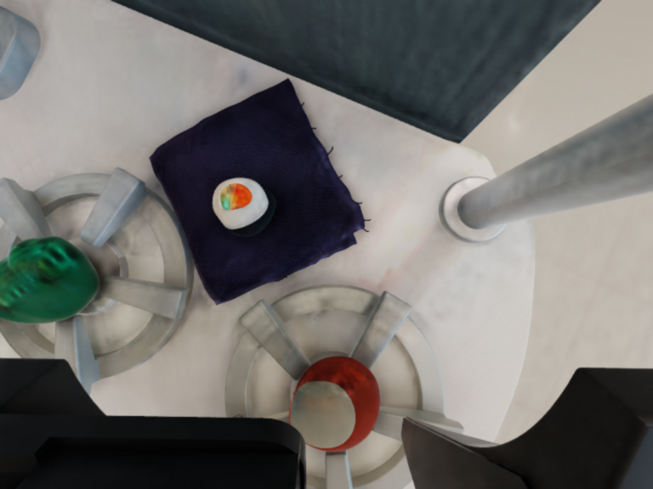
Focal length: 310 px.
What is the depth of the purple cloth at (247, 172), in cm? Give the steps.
True size: about 11.4 cm
Opposite edges: (218, 111), (296, 271)
Size in pixels = sqrt((296 - 218)^2 + (271 - 111)^2) = 178 px
Depth = focal length * true size / size in pixels = 310 * 11.4 / 178 = 19.9 cm
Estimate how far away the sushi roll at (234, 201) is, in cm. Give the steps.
True size: about 3.4 cm
Opposite edges: (216, 188), (266, 224)
Size in pixels = sqrt((266 - 216)^2 + (224 - 188)^2) = 62 px
Depth = focal length * true size / size in pixels = 310 * 3.4 / 62 = 17.0 cm
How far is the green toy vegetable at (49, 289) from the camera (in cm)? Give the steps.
True size: about 4.5 cm
Opposite edges: (49, 236), (49, 322)
Size in pixels = 322 - 236 = 86 px
Depth = focal length * true size / size in pixels = 310 * 4.5 / 86 = 16.2 cm
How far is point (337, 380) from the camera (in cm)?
15.3
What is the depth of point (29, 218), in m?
0.180
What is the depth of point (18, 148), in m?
0.208
